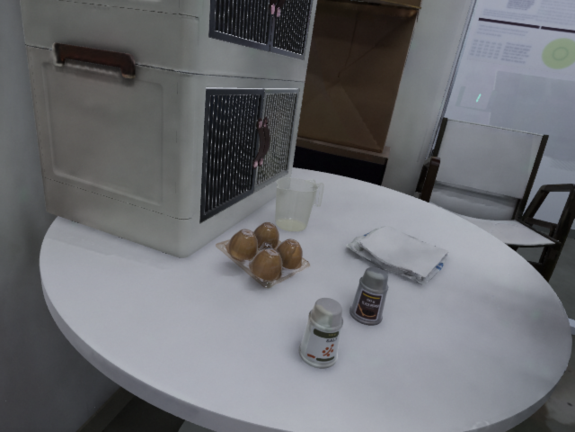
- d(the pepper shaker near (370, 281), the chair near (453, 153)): 1479 millimetres.
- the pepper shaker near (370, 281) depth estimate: 451 millimetres.
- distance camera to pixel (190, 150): 492 millimetres.
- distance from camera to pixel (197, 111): 483 millimetres.
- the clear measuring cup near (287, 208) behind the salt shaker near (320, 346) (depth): 293 millimetres.
